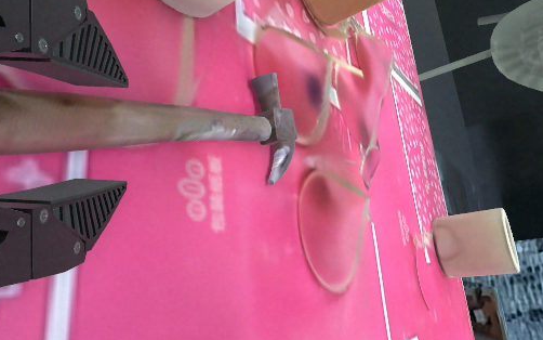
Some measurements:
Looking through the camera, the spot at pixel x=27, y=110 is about 175 mm away.
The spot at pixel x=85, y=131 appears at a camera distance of 198 mm.
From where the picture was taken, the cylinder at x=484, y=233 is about 721 mm away.
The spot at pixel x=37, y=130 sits 178 mm from the camera.
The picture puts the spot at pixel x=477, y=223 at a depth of 738 mm.
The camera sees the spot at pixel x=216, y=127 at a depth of 285 mm.
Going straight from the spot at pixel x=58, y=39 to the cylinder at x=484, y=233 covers 771 mm.
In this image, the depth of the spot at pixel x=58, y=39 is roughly 135 mm.
